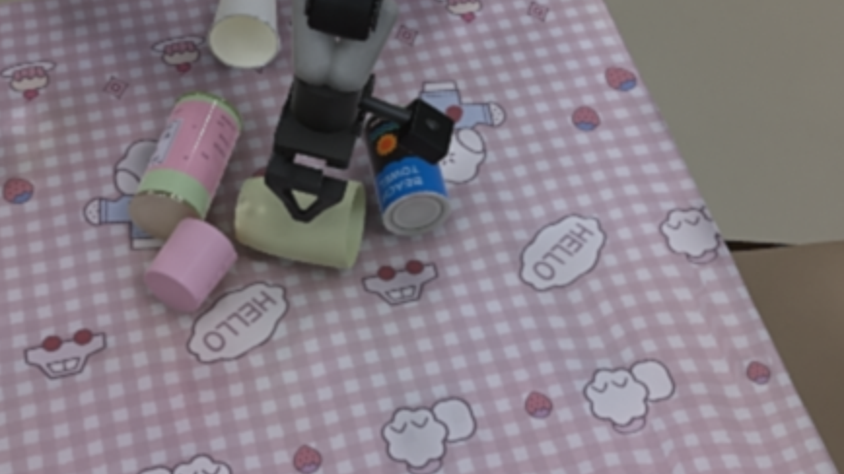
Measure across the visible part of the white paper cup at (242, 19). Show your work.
True size ≈ 6.3 cm
Edge pixels: (213, 19), (275, 19)
Apparent size = 275 − 213 = 62 px
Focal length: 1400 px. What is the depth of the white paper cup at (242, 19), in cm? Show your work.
Distance from the camera = focal length × true size / apparent size = 1400 × 6.3 / 62 = 142.3 cm
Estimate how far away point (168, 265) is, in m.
1.235
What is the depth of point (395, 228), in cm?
132.4
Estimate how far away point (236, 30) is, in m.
1.496
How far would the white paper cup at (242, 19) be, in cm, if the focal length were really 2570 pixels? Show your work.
Distance from the camera = focal length × true size / apparent size = 2570 × 6.3 / 62 = 261.1 cm
